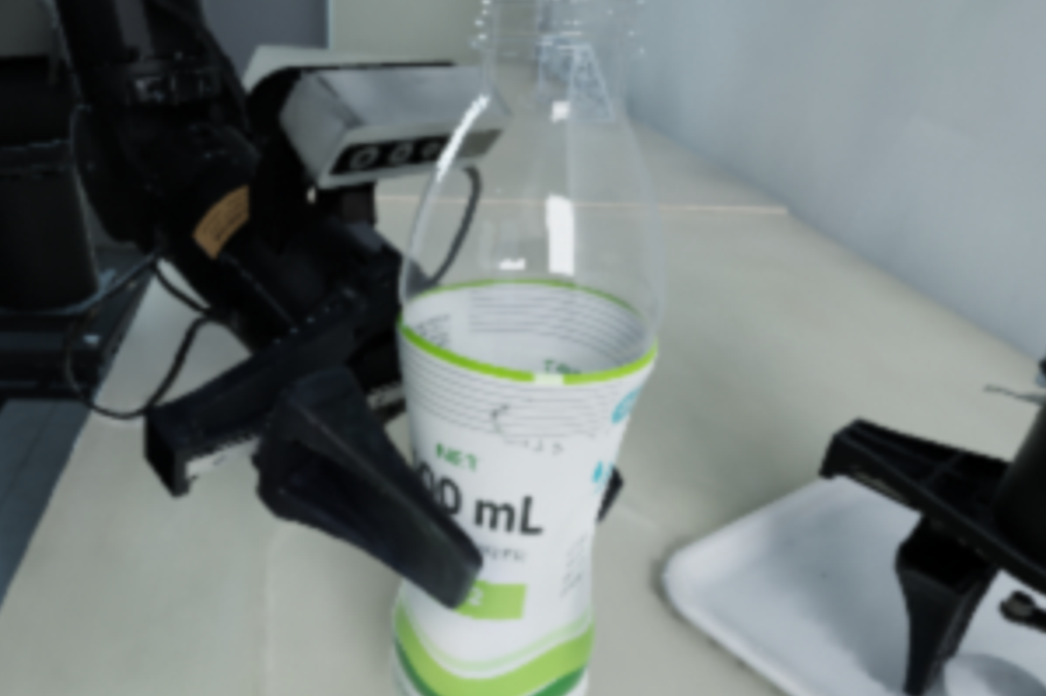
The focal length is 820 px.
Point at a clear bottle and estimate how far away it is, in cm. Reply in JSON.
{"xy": [557, 211], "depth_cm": 17.9}
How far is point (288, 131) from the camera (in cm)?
23.2
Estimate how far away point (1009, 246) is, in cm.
67.0
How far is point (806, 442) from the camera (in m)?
0.512
